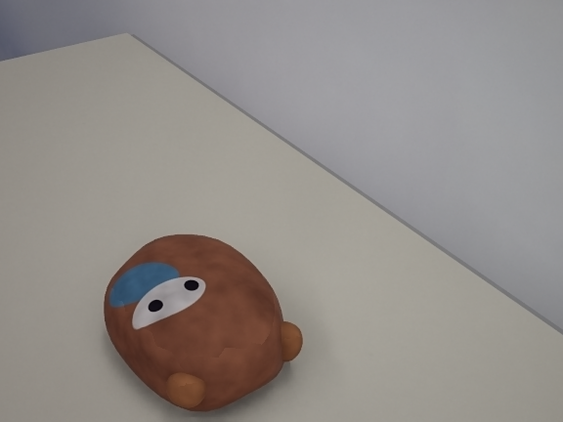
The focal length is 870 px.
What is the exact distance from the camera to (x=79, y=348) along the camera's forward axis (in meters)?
0.43

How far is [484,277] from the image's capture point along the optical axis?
1.596 feet

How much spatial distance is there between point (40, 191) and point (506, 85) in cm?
28.7

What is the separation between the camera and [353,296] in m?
0.47

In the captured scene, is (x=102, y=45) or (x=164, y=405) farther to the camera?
(x=102, y=45)

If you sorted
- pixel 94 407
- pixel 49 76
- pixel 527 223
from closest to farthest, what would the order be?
1. pixel 94 407
2. pixel 527 223
3. pixel 49 76

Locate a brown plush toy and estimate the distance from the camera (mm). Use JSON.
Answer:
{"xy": [232, 339], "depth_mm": 376}

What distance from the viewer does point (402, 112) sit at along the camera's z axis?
0.50 m

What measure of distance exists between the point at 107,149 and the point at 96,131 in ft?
0.09

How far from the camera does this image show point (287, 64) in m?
0.58

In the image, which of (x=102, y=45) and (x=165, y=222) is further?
(x=102, y=45)

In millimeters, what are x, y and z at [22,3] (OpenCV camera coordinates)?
(-274, -221, 936)

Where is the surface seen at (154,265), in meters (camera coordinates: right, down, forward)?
(-0.059, 0.025, 0.407)

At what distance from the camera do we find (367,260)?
0.49 m

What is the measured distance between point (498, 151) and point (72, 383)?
0.24 meters

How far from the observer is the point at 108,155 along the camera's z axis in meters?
0.58

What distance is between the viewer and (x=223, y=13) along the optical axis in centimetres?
61.9

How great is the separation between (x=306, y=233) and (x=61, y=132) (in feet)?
0.65
